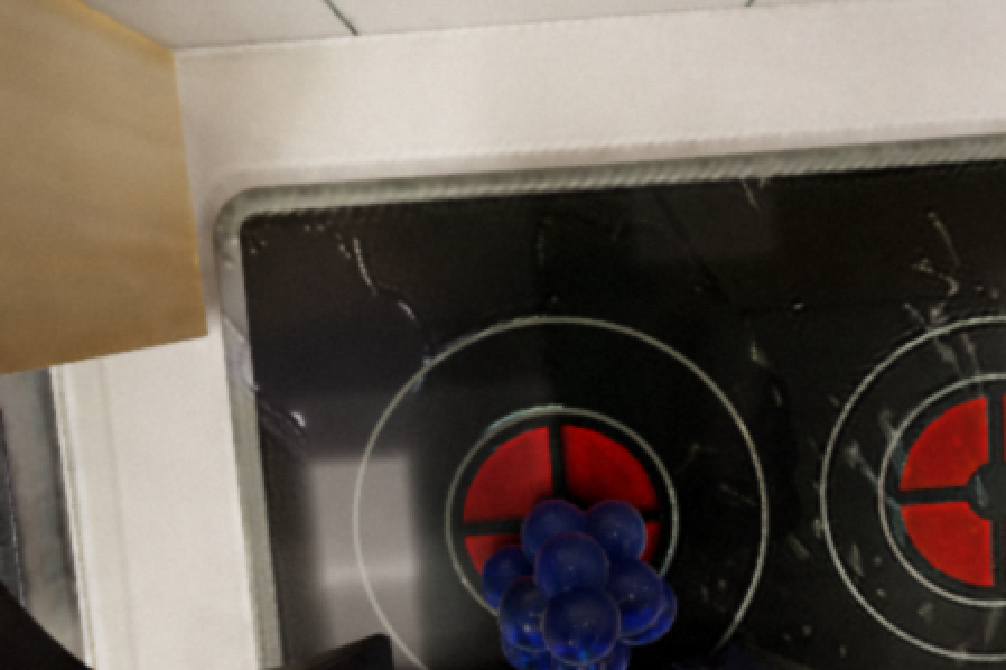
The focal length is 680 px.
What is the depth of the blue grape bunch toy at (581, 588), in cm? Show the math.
Actual span ≈ 4.7 cm
Edges: (511, 665), (642, 523)
Span in pixels = √((642 − 511)² + (665 − 523)²) = 193 px
Distance = focal length × actual span / span in pixels = 680 × 4.7 / 193 = 16.6 cm
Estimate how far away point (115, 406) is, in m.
0.181
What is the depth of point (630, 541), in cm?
16.5
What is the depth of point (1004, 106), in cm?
17.6
